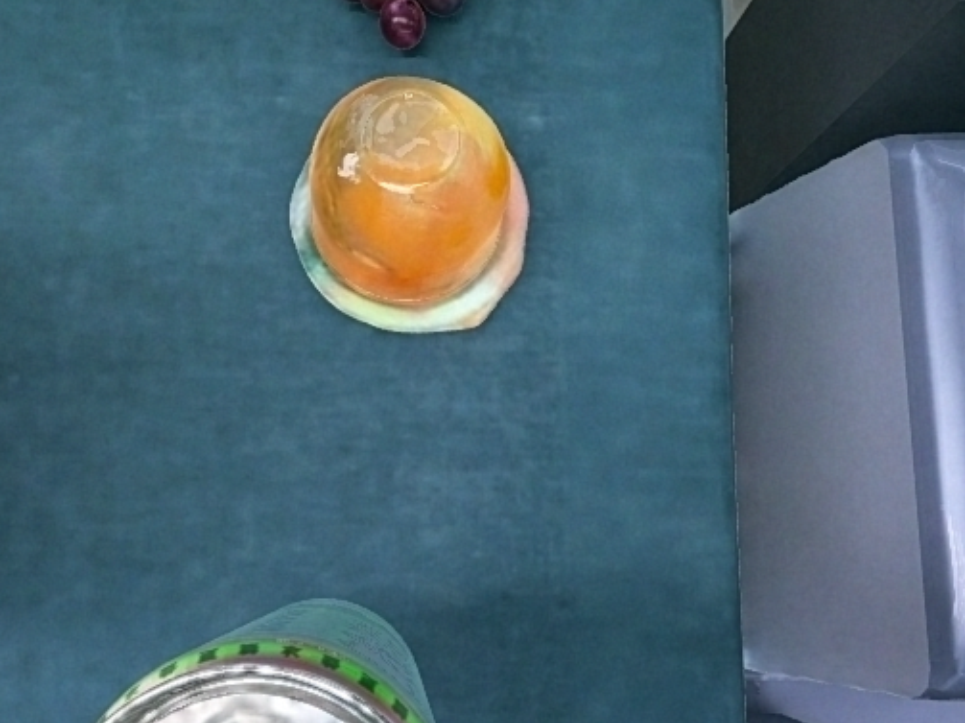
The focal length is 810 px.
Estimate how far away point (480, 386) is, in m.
0.308
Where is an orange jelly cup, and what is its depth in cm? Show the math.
Location: (415, 196)
Endpoints: (366, 322), (465, 96)
Size in the image = sqrt((465 - 366)**2 + (322 - 96)**2) = 247 px
Physical size ~ 8.6 cm
Depth = focal length * physical size / size in the image = 810 * 8.6 / 247 = 28.2 cm
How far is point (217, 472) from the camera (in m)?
0.303
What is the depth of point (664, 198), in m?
0.318
